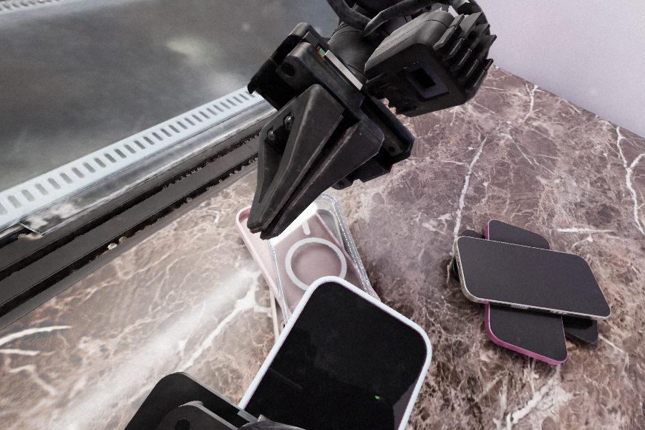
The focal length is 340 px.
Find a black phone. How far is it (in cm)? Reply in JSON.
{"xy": [494, 274], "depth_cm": 33.0}
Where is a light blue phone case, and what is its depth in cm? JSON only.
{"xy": [308, 292], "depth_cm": 18.1}
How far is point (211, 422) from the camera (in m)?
0.083
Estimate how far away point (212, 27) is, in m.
0.580
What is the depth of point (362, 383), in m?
0.170
